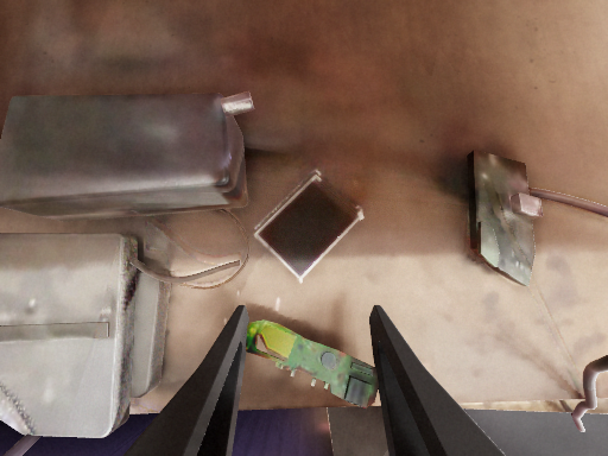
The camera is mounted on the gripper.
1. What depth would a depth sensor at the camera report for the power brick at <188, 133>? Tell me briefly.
I'd say 129 millimetres.
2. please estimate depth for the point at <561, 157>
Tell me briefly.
Somewhere near 165 millimetres.
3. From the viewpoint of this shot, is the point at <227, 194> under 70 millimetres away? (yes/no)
No
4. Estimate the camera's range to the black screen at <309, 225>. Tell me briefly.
That's 157 millimetres.
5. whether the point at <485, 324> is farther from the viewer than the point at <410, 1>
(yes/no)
No
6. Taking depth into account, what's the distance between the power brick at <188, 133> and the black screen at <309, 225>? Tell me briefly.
Around 85 millimetres.
